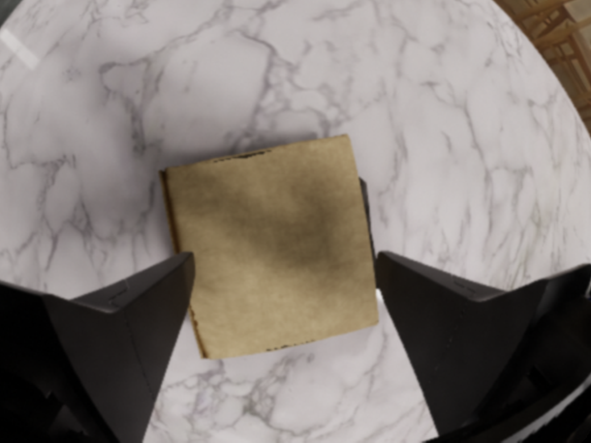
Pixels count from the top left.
Query: Calculate the tool-frame translation, excluding approach, that aligns the gripper with the point at (484, 111). Use a full sentence.
Result: In the wrist camera view, aligning the jaws with the point at (484, 111) takes a move of 0.182 meters to the right and 0.075 meters up.
Query: Hey, is the flat brown cardboard package located at (255, 232) within 0.02 meters of your fingertips right now?
Result: nope
Query: Relative to the gripper, how far over to the left or right is the point at (475, 261)? Use a full sentence.
Result: The left/right displacement of the point at (475, 261) relative to the tool tip is 0.163 meters to the right.
Query: Measured only along the gripper's pointing direction, how far away from the fingertips is the point at (484, 111)? Use a full sentence.
Result: In the gripper's forward direction, the gap from the tips to the point at (484, 111) measures 0.100 meters.
Query: Going 0.046 meters along the direction the fingers point: short of the point at (475, 261) still?
Result: yep
